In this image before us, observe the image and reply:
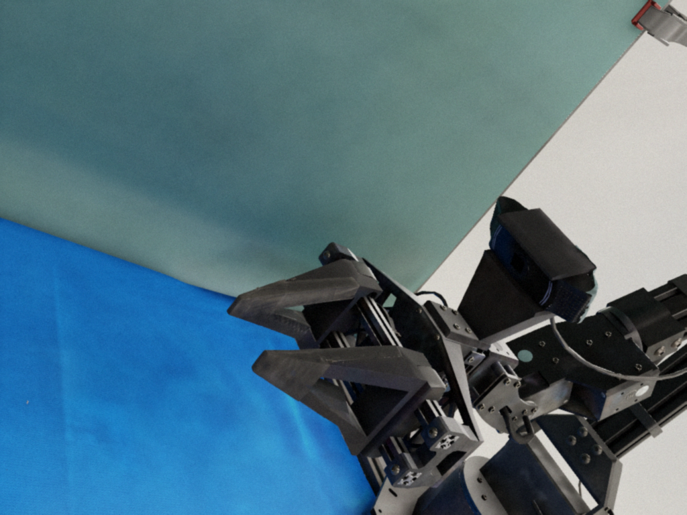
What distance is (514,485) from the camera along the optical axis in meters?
0.68

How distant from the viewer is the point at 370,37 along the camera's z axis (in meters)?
0.80

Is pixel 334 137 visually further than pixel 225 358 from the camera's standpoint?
Yes

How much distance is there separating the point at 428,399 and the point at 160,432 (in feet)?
1.13

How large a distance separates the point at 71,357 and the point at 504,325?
0.41 m

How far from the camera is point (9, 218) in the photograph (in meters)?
0.75

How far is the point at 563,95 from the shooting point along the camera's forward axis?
0.94m

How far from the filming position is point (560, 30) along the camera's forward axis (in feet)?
2.88

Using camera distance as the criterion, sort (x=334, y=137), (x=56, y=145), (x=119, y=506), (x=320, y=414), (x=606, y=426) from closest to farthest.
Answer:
(x=320, y=414) < (x=119, y=506) < (x=606, y=426) < (x=56, y=145) < (x=334, y=137)

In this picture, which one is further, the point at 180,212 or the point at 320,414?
the point at 180,212

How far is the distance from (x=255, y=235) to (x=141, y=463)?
36.3cm

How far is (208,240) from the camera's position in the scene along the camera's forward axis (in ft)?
2.89

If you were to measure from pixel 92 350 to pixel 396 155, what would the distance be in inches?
16.95

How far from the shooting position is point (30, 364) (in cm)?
61.4

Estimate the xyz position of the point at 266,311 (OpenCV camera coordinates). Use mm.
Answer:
(-42, 29, 395)

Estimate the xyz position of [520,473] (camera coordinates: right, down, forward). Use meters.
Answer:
(0.163, 0.199, 0.676)

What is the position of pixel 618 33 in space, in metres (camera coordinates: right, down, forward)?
(0.340, -0.277, 0.909)

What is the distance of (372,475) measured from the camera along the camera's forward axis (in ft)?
2.54

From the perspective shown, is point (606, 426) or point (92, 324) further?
point (92, 324)

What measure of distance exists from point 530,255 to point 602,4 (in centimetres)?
58.6

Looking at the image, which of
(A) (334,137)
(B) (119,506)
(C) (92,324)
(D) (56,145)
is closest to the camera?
(B) (119,506)

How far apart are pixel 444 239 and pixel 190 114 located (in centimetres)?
41.0

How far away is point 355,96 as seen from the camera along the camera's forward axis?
0.83m
